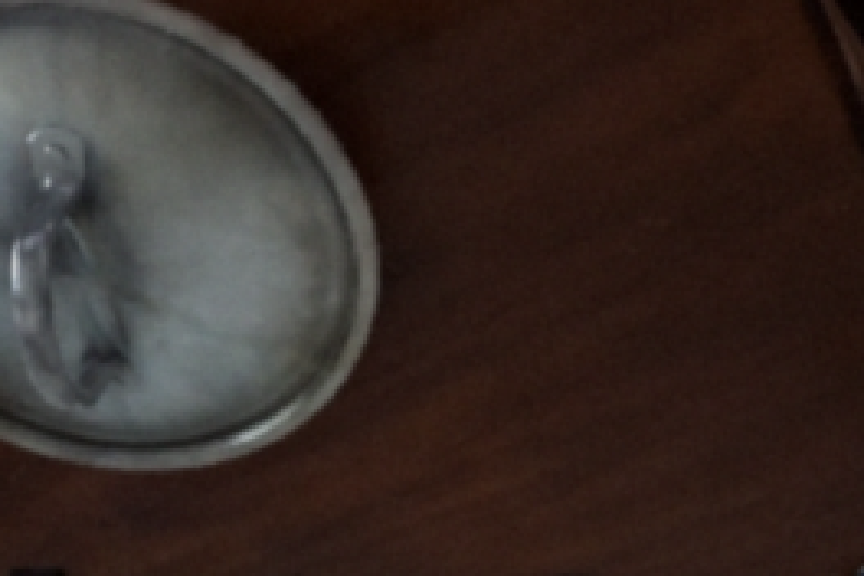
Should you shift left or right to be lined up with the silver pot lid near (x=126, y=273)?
left
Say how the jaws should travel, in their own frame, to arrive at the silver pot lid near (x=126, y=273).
6.7 cm to the left / 4.7 cm down / 13.3 cm forward
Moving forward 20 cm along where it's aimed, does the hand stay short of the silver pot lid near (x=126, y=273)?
no
